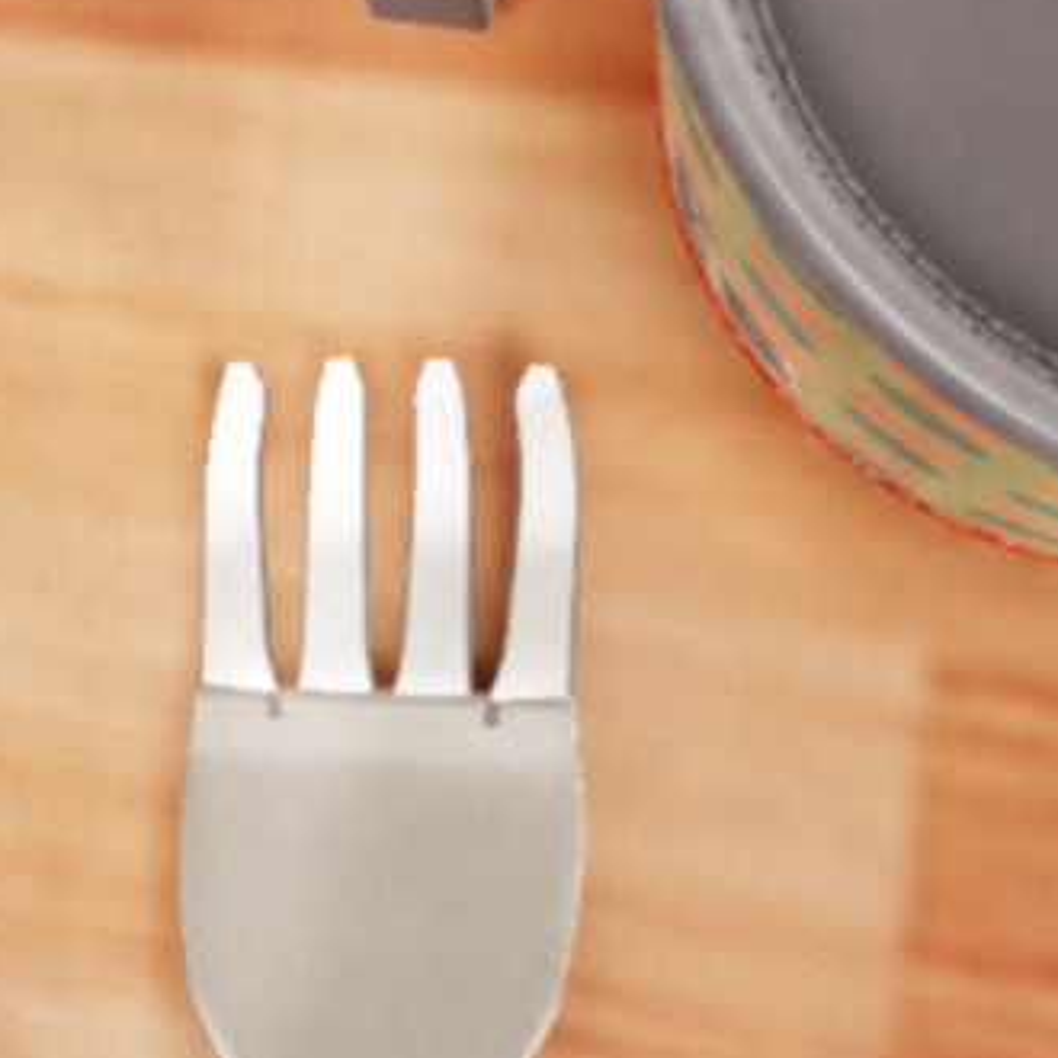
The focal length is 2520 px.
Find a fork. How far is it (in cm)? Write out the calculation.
Position in the image: (315, 998)
Edges: (185, 745), (580, 745)
Apparent size = 580 - 185 = 395 px
Physical size ≈ 2.6 cm
Depth = focal length · physical size / apparent size = 2520 · 2.6 / 395 = 16.6 cm
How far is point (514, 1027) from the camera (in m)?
0.16
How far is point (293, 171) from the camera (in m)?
0.17
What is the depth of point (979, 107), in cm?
11.8
